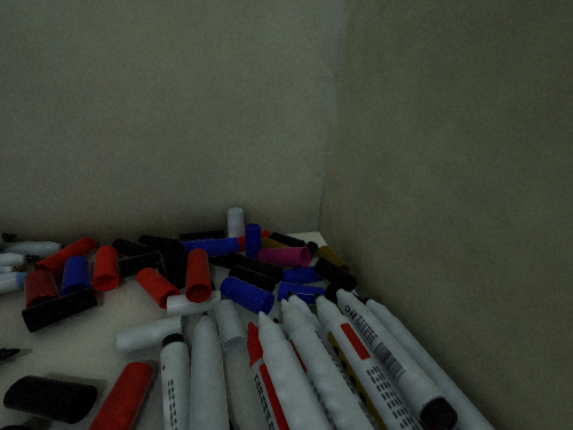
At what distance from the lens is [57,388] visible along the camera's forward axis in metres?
0.137

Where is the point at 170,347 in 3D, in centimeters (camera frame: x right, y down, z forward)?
(-6.8, 8.0, 16.0)

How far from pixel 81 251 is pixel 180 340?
151 mm

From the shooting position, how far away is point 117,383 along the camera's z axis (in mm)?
139

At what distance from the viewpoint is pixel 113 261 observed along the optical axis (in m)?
0.234

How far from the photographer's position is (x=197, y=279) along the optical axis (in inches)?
7.19

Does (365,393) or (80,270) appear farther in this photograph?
(80,270)

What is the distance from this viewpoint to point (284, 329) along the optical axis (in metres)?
0.171

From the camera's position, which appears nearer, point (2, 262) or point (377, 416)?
point (377, 416)

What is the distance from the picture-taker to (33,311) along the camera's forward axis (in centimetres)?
18.1

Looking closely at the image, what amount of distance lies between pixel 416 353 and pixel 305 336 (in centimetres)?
6.1

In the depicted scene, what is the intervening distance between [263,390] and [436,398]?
0.084 meters

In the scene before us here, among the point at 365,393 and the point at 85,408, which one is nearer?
the point at 365,393

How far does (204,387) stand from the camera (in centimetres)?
13.0

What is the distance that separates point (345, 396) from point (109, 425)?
0.353 ft

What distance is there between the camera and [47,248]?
0.825 feet

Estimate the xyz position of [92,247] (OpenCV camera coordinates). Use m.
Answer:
(-0.180, 0.033, 0.262)
